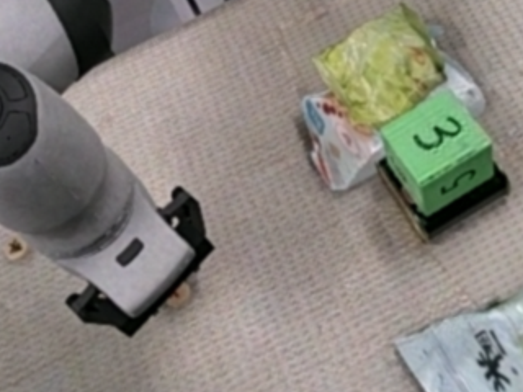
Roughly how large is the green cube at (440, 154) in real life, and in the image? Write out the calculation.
Real size ≈ 9.0 cm
Endpoints: (413, 109), (464, 192)
Size in the image = sqrt((464 - 413)^2 + (192 - 109)^2) = 97 px
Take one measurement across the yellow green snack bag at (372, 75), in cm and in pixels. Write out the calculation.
Real size ≈ 10.7 cm
Endpoints: (338, 98), (429, 38)
Size in the image = sqrt((429 - 338)^2 + (98 - 38)^2) = 109 px
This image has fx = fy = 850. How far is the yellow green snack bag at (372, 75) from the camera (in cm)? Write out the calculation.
Depth = focal length * real size / size in the image = 850 * 10.7 / 109 = 83.4 cm
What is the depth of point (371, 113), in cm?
81.0
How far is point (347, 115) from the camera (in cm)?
82.4
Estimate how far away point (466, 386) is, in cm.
70.7
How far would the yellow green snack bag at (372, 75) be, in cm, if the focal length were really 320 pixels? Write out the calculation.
Depth = focal length * real size / size in the image = 320 * 10.7 / 109 = 31.4 cm
